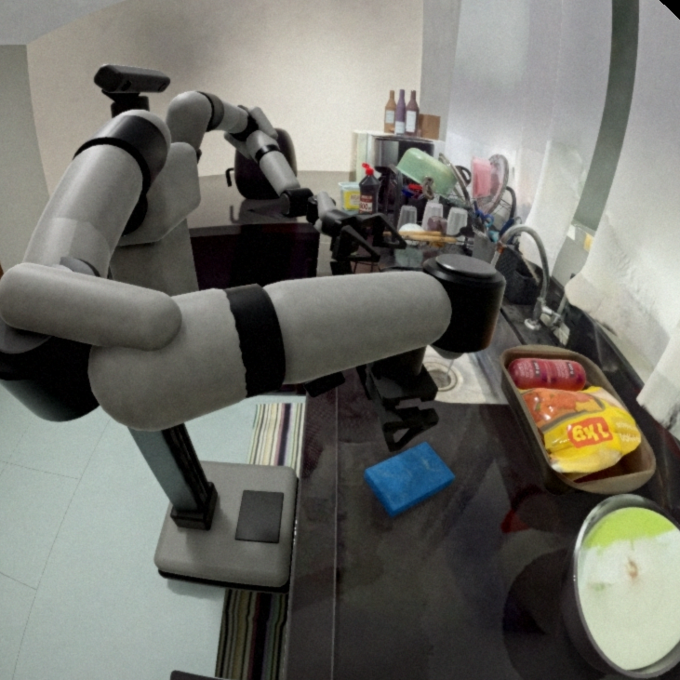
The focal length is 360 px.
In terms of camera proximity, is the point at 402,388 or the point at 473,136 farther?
the point at 473,136

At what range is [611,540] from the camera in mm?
324

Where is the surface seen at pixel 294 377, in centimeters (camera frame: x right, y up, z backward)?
(-2.5, -2.0, -19.5)

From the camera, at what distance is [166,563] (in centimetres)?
90.7

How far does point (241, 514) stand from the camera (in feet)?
3.552

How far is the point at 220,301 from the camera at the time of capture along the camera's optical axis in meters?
0.173

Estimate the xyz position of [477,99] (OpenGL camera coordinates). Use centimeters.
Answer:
(53.1, 92.3, -108.6)

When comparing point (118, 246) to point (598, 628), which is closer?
point (598, 628)

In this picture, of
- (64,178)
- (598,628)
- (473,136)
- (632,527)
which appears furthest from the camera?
(473,136)

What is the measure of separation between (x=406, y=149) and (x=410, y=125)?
19.16 inches

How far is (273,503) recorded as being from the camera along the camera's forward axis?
1.131 meters

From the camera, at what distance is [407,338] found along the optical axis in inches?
8.63

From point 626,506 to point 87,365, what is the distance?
1.982 feet

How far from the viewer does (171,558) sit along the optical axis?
919 millimetres

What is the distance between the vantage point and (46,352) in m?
0.134

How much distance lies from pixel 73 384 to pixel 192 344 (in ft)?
0.250

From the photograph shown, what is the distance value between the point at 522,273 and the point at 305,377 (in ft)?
2.982
